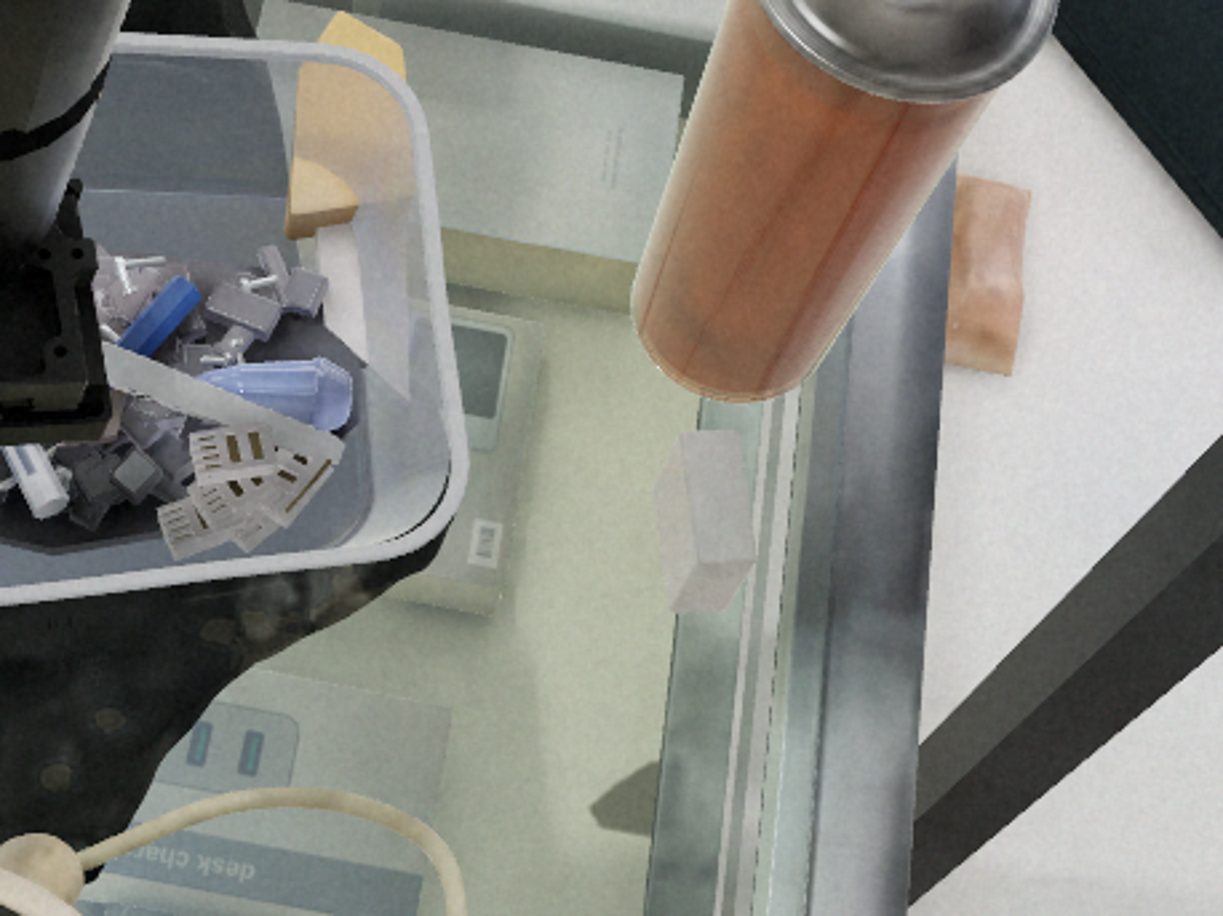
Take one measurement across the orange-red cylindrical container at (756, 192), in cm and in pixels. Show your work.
Real span ≈ 5.5 cm
Edges: (676, 152), (886, 259)
Apparent span = √((886 − 676)² + (259 − 152)²) = 236 px
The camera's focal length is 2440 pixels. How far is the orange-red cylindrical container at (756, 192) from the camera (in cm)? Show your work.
Depth = focal length × real span / apparent span = 2440 × 5.5 / 236 = 56.9 cm
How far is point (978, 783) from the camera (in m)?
1.179
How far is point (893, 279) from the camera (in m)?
0.655
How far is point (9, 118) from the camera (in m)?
0.386
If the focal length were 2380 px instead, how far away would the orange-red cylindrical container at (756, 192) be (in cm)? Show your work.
Depth = focal length × real span / apparent span = 2380 × 5.5 / 236 = 55.5 cm
